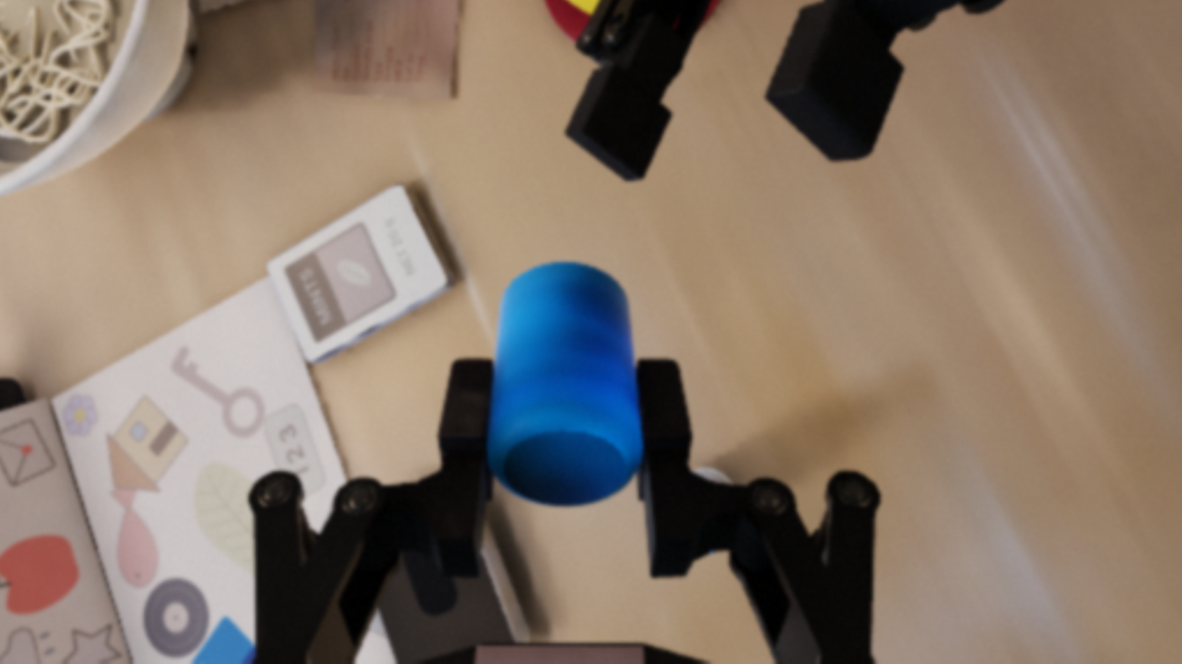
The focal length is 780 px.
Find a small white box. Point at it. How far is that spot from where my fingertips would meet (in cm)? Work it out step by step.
Where the fingertips would meet: pixel (565, 400), depth ~ 14.1 cm
Small white box: pixel (372, 282), depth ~ 38.7 cm
Ahead = object depth - fingertip depth = 38.7 - 14.1 = 24.6 cm
Right of the fingertips ~ -9.7 cm
Down from the fingertips ~ -1.0 cm
Total distance = sqrt(ahead**2 + right**2 + down**2) = sqrt(24.6**2 + (-9.7)**2 + (-1.0)**2) = 26.5 cm
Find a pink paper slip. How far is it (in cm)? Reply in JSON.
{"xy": [402, 33], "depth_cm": 40.5}
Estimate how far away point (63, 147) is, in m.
0.329
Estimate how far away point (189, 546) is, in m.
0.406
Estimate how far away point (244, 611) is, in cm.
39.5
